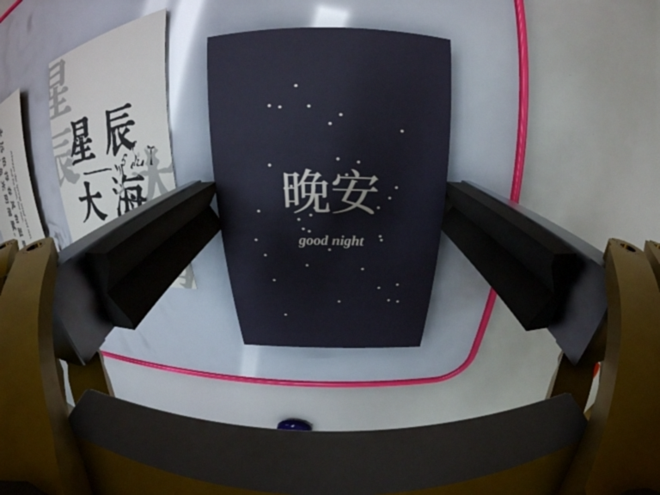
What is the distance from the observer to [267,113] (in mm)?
97

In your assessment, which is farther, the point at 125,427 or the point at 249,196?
the point at 249,196

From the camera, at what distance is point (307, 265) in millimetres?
122

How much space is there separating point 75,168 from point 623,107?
1.073 ft

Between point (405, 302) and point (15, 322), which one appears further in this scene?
point (405, 302)

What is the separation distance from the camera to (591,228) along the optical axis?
12.9cm

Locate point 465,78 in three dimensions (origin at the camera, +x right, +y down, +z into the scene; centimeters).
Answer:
(5.7, -7.1, 9.7)

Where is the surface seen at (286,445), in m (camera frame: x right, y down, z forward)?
(-0.003, 0.014, 0.017)

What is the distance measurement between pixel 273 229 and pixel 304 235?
0.50 inches

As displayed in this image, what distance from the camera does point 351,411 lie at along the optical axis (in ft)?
0.647

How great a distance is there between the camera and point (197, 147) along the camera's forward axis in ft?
0.373

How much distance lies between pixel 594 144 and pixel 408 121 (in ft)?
0.402

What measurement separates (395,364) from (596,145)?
0.181m

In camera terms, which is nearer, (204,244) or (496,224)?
(496,224)

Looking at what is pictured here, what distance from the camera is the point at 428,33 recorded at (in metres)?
0.090

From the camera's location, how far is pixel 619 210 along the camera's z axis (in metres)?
0.122

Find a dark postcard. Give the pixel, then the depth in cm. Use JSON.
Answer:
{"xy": [336, 225], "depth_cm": 11.5}

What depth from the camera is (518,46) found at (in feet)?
0.287
